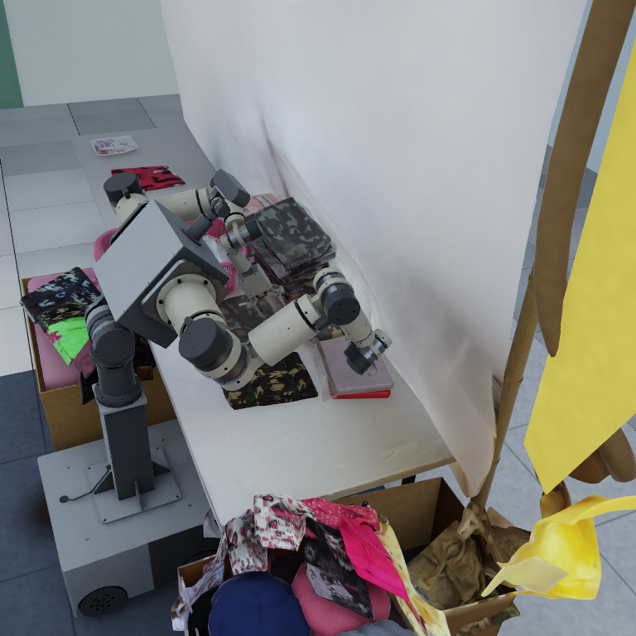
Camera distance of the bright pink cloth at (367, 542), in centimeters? Approx. 156 cm.
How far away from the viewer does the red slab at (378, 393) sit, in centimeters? Approx. 218 cm.
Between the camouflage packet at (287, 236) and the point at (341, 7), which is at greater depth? The camouflage packet at (287, 236).
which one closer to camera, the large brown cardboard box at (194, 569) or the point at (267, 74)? The large brown cardboard box at (194, 569).
